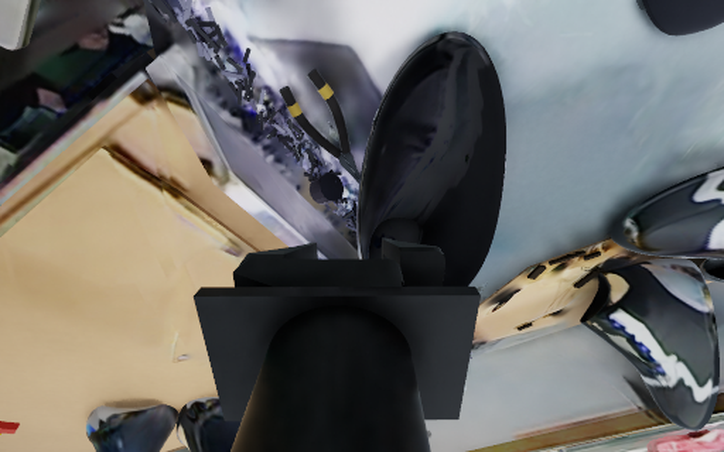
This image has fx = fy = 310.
(1) How far should you strafe to line up with the dark pliers seen at (342, 154)? I need it in cm.
Solution: left: 0.9 cm
(2) Operator question: is point (105, 287) to the gripper's left in this view?
1: Yes
2: No
Solution: 1
(3) Robot self-check: advance 7 cm in gripper direction; still short of the dark pliers seen at (342, 154)?
1: Yes
2: No
Solution: 1
(4) What's the left-right separation from the fingertips to point (16, 287)?
1: right: 39.5 cm
2: left: 39.5 cm
Solution: 2
(5) How far in front of the end effector tip, along its axis, is point (16, 287)?
1: 4.2 cm
2: 11.3 cm
3: 18.4 cm
4: 6.9 cm
Solution: 2
